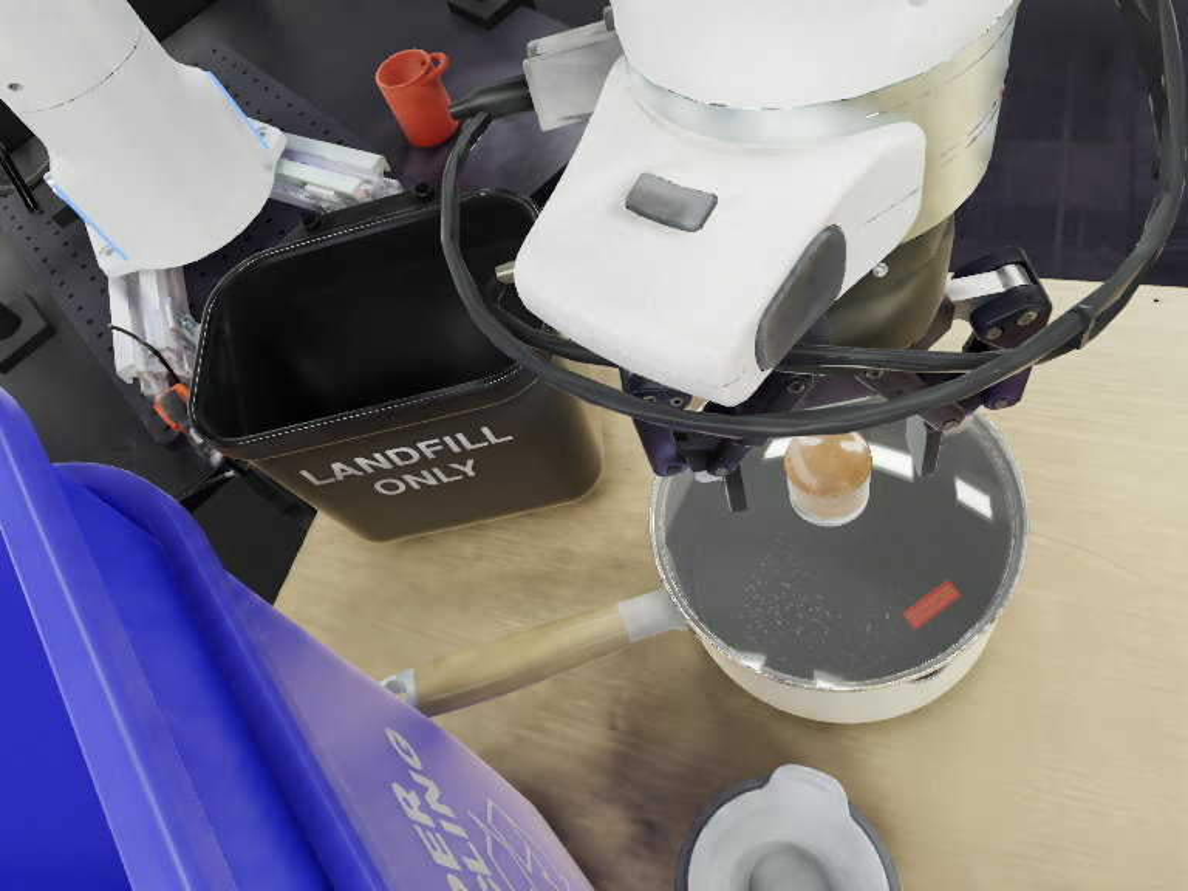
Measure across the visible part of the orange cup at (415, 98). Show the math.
Actual span ≈ 5.3 cm
Opposite edges: (388, 102), (447, 94)
Span in pixels = √((447 - 388)² + (102 - 94)²) = 60 px
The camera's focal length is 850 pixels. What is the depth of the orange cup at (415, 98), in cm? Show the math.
Depth = focal length · actual span / span in pixels = 850 · 5.3 / 60 = 75.1 cm
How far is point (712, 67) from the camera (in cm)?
16.8
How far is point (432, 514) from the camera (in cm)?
49.6
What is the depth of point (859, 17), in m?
0.155
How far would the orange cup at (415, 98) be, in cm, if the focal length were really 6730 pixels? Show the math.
Depth = focal length · actual span / span in pixels = 6730 · 5.3 / 60 = 594.5 cm
